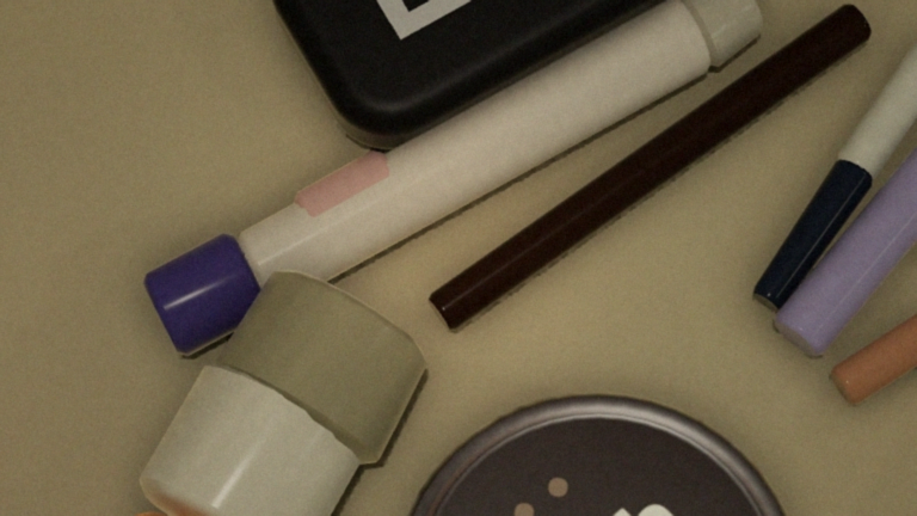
(1) How long is the dark brown pencil located at column 804, row 65, as best you can tell (cm)?
Solution: 9.5 cm
(2) I'd like the distance from the camera to the orange-brown stick located at column 897, row 358. (in cm)
Solution: 54.5 cm
(3) distance from camera to the lavender purple stick located at column 879, row 250 (cm)?
Solution: 54.7 cm
